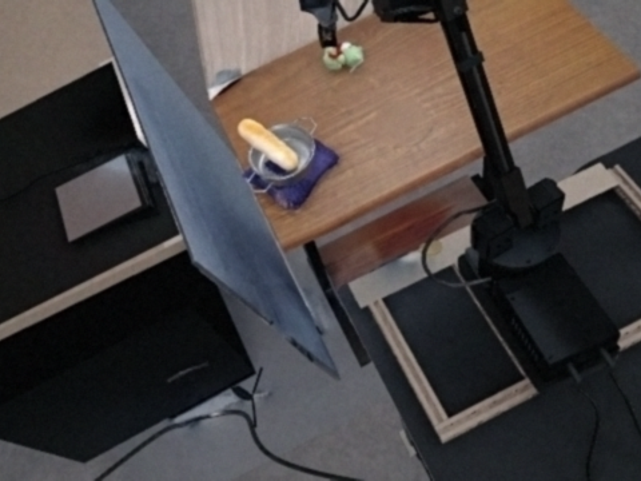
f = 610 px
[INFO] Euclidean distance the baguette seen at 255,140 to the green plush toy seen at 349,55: 23.4 cm
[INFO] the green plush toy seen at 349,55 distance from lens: 98.3 cm
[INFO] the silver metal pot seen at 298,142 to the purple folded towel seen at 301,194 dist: 9.4 cm
